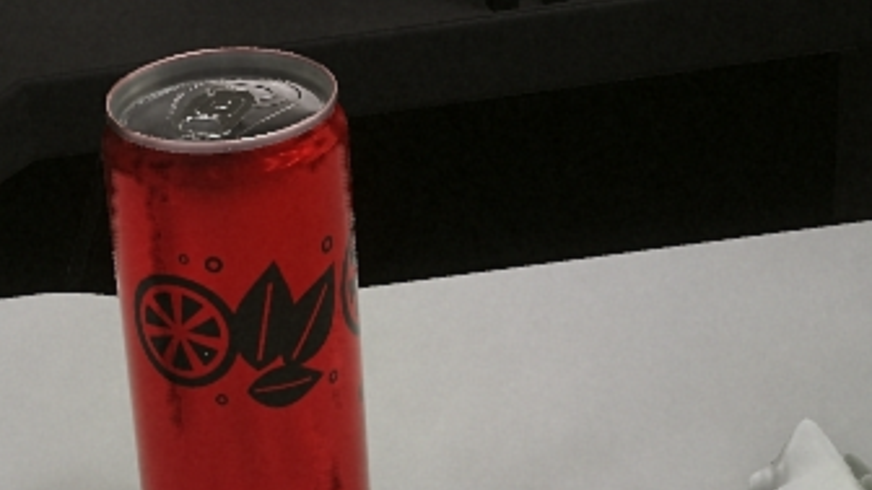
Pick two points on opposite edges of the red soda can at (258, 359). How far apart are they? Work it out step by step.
Real size ≈ 5.6 cm
Edges: (127, 374), (362, 348)
Apparent size = √((362 − 127)² + (374 − 348)²) = 236 px
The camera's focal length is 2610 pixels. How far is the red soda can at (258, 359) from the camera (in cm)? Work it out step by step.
Distance = focal length × real size / apparent size = 2610 × 5.6 / 236 = 61.9 cm
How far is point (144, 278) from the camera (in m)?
0.597
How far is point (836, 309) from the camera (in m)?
0.782
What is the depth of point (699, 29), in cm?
96.1
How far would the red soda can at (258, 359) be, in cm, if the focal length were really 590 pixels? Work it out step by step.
Distance = focal length × real size / apparent size = 590 × 5.6 / 236 = 14.0 cm
